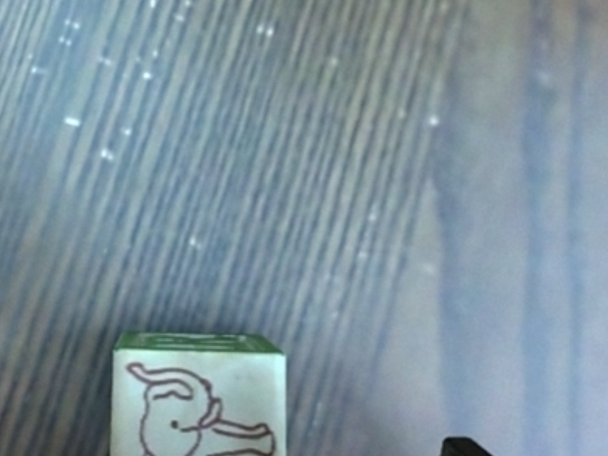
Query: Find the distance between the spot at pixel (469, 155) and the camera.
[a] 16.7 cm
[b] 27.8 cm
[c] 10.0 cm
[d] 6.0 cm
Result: [a]
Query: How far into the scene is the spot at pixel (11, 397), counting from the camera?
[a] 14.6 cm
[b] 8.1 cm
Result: [a]
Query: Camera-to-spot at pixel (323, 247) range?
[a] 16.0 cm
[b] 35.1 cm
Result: [a]
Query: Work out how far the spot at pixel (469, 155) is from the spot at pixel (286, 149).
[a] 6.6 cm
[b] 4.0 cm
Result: [b]
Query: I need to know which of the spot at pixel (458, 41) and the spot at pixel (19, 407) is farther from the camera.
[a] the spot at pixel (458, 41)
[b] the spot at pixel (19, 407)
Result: [a]
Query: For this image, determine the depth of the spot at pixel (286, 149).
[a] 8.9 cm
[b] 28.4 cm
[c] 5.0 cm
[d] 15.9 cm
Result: [d]
